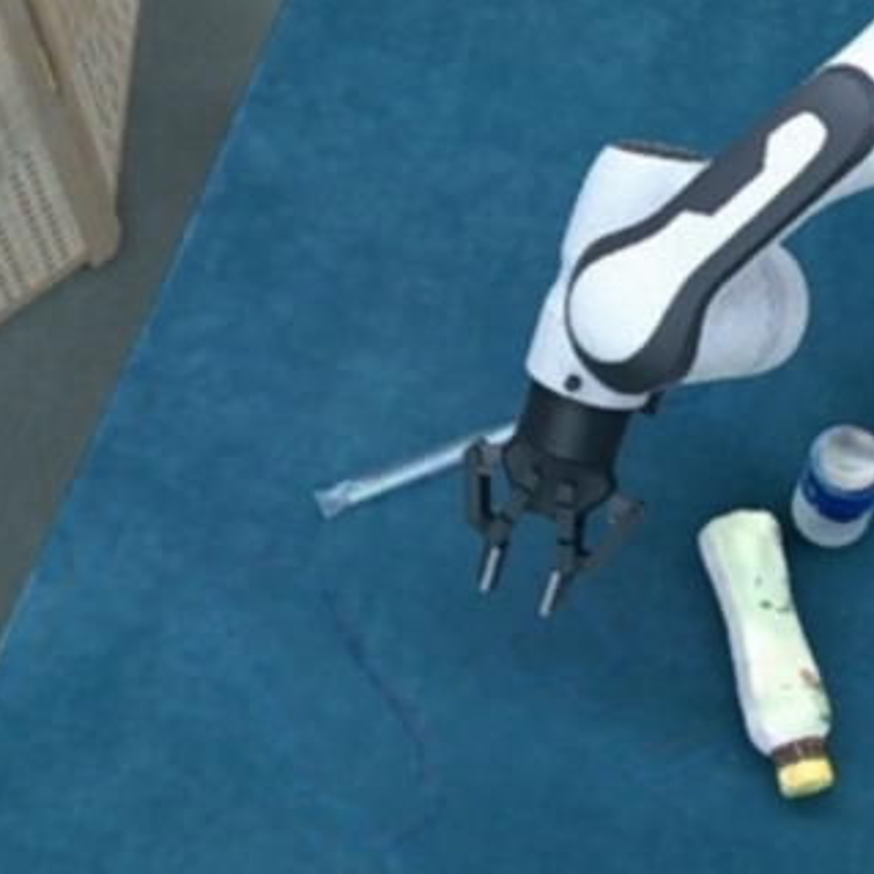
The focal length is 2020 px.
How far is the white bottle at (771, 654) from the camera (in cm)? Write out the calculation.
Real span ≈ 19.9 cm
Edge pixels: (735, 512), (799, 762)
Apparent span = √((799 − 735)² + (762 − 512)²) = 258 px
Distance from the camera = focal length × real span ÷ apparent span = 2020 × 19.9 ÷ 258 = 155.8 cm
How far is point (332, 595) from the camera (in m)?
1.589
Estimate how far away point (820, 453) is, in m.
1.559
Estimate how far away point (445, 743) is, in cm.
154.2
